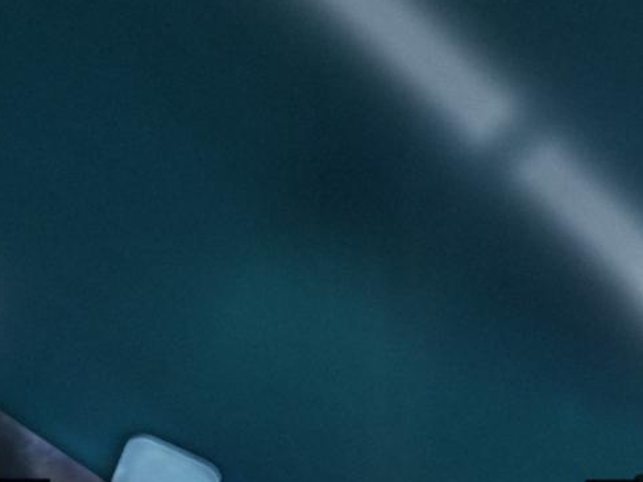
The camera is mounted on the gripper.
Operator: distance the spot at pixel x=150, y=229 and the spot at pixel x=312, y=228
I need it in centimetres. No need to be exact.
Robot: Somewhere around 8 centimetres.
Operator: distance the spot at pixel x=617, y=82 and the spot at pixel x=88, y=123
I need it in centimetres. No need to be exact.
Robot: Somewhere around 23 centimetres.
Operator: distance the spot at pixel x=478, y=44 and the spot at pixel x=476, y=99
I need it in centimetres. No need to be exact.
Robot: Somewhere around 2 centimetres.
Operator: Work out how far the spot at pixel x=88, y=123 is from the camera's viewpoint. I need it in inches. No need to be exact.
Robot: Roughly 10 inches from the viewpoint.
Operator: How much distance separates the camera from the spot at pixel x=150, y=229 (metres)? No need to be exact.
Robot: Its depth is about 0.27 metres.
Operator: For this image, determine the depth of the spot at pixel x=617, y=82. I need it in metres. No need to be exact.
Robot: Approximately 0.21 metres.
